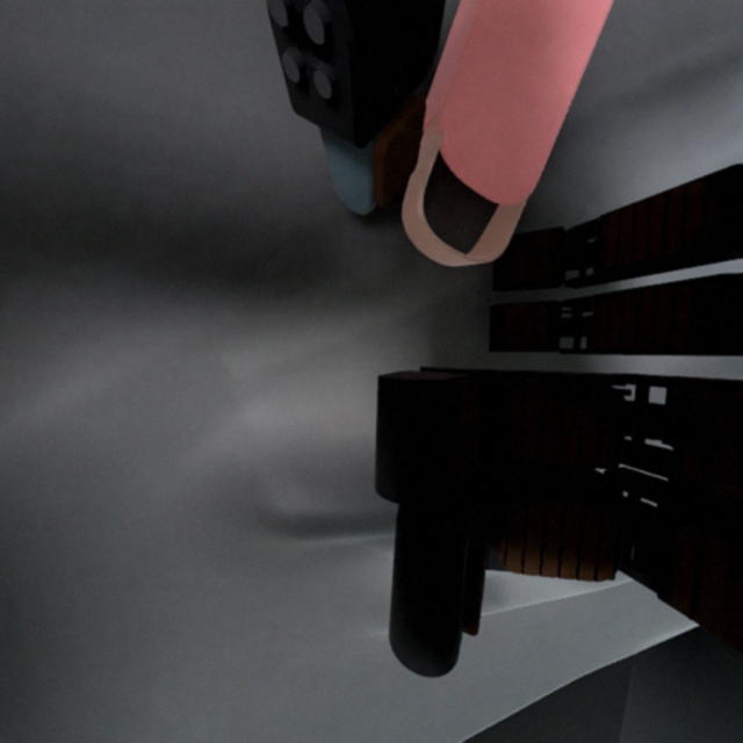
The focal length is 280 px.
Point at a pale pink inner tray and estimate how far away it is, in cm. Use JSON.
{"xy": [497, 229], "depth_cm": 10.2}
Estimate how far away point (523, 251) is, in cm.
10.4
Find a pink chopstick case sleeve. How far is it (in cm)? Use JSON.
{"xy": [529, 64], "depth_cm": 8.1}
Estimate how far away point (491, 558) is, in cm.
6.2
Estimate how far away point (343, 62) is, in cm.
4.4
